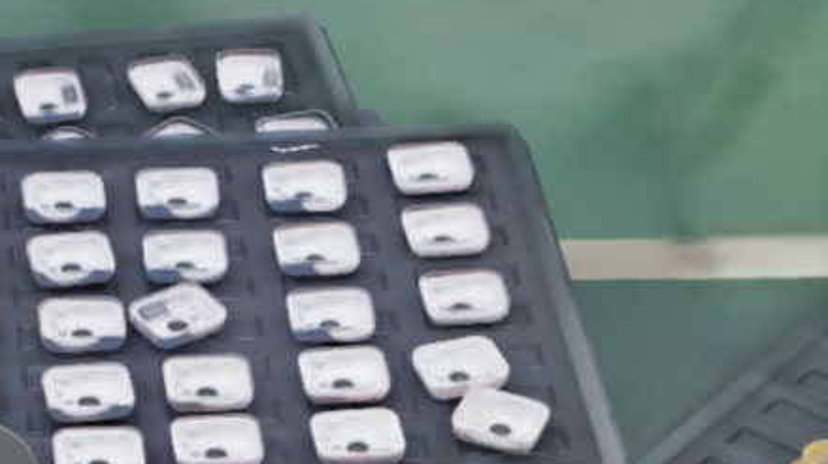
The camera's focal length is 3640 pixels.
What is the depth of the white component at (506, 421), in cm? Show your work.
Physical span ≈ 4.4 cm
Endpoints: (456, 408), (542, 431)
Span in the image = √((542 - 456)² + (431 - 408)²) = 89 px
Depth = focal length · physical span / span in the image = 3640 · 4.4 / 89 = 180.0 cm
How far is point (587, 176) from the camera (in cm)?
214.8
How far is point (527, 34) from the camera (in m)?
2.27
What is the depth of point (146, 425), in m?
1.77
